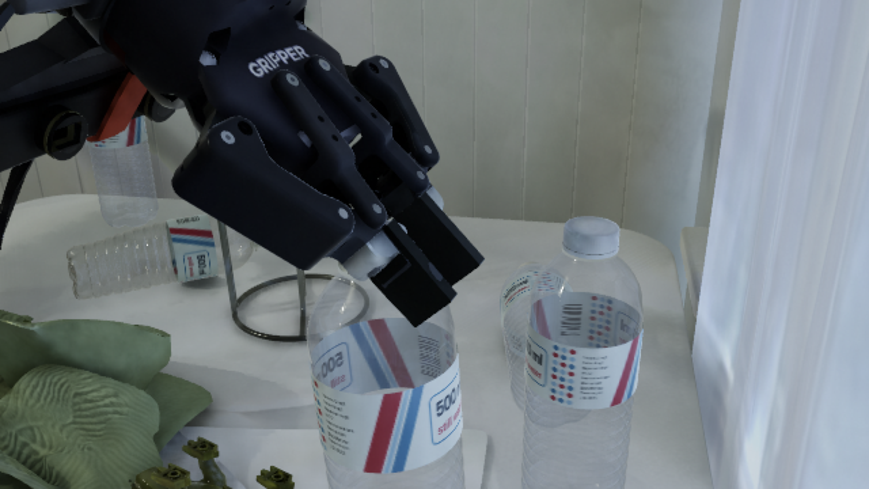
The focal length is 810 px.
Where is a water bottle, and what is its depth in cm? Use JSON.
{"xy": [580, 313], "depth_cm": 42.3}
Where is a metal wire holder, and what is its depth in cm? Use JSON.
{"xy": [228, 268], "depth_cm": 72.3}
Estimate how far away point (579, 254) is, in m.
0.427
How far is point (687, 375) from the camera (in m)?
0.648
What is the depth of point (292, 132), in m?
0.297
